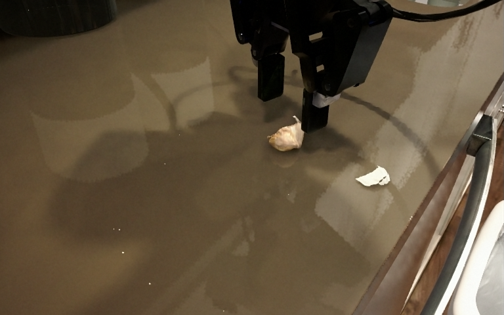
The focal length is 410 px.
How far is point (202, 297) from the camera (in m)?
0.246
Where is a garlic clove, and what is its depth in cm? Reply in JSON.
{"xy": [289, 138], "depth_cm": 34.0}
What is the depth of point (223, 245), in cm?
27.5
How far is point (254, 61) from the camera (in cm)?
33.7
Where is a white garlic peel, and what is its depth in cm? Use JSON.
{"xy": [369, 177], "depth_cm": 32.0}
